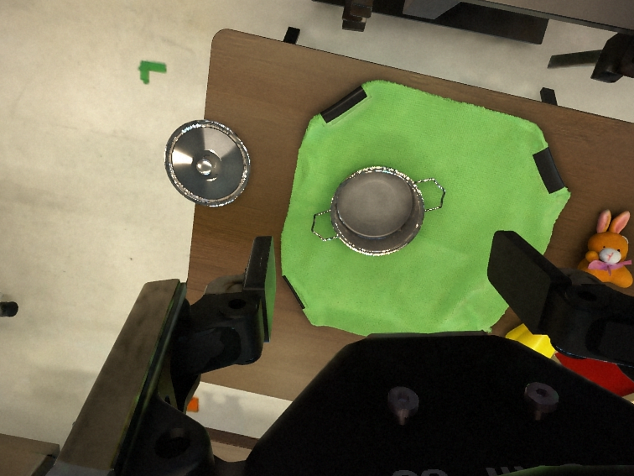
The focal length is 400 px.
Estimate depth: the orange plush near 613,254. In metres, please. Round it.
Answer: 0.42 m from the camera.
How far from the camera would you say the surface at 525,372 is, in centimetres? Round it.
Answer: Roughly 9 cm from the viewpoint.
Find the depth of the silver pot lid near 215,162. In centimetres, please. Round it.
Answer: Its depth is about 44 cm.
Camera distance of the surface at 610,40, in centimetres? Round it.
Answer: 41 cm from the camera.
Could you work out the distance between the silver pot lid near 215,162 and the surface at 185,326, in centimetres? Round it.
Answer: Close to 36 cm.
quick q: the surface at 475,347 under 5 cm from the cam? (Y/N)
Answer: N.
